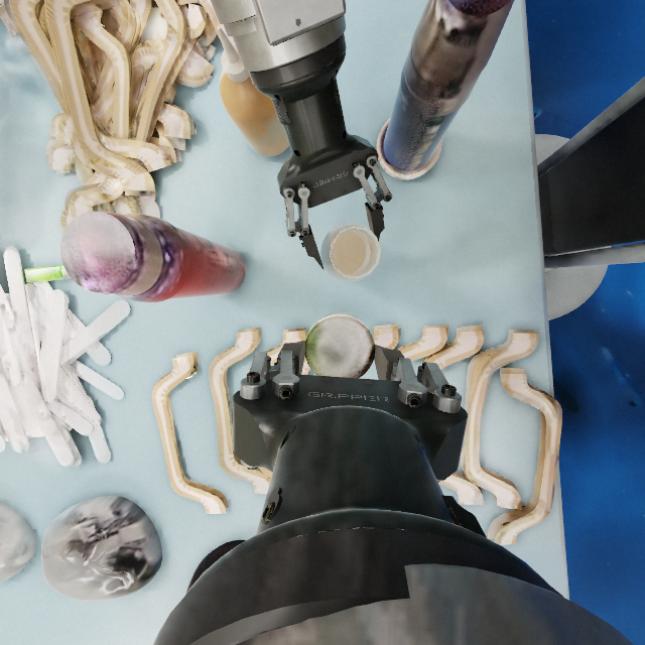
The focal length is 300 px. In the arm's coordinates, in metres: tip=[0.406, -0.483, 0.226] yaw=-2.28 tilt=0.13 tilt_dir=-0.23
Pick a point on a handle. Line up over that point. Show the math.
Handle: pixel (512, 385)
Going straight down, the gripper lands at: (343, 317)
Offset right in the picture ~ 0.251 m
Offset up in the picture ~ -0.080 m
Picture right, in the arm's axes = (cos(yaw), sin(yaw)) = (cos(-2.28), sin(-2.28)) = (-0.651, -0.759)
Picture up, in the arm's axes = (-sin(yaw), cos(yaw)) = (0.759, -0.651)
Move = offset right * picture right + offset up * picture up = 0.251 * (-0.651, -0.759) + (-0.080) * (0.759, -0.651) = (-0.224, -0.138) m
Target = tip + move = (0.406, -0.483) + (-0.224, -0.138) = (0.182, -0.621) m
Distance to move = sqrt((-0.224)**2 + (-0.138)**2) = 0.263 m
Lined up already (within 0.02 m)? 0.263 >= 0.02, so no
